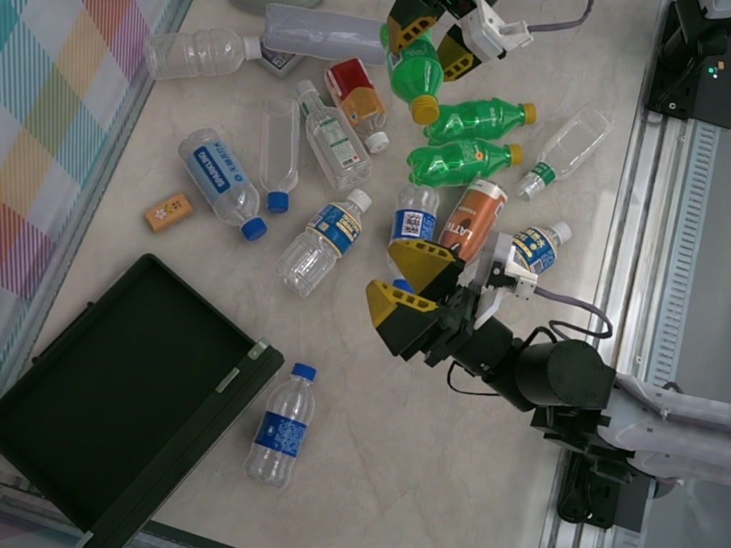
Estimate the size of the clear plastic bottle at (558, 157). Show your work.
Real size ≈ 14.6 cm
Opposite edges: (533, 183), (604, 112)
Apparent size = √((604 − 533)² + (183 − 112)²) = 100 px
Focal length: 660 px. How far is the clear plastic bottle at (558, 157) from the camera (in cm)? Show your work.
Depth = focal length × real size / apparent size = 660 × 14.6 / 100 = 96.4 cm
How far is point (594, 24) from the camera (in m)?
1.041
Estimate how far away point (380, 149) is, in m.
0.942
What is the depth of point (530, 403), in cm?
63.0
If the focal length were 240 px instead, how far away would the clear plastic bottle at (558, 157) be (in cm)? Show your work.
Depth = focal length × real size / apparent size = 240 × 14.6 / 100 = 35.0 cm
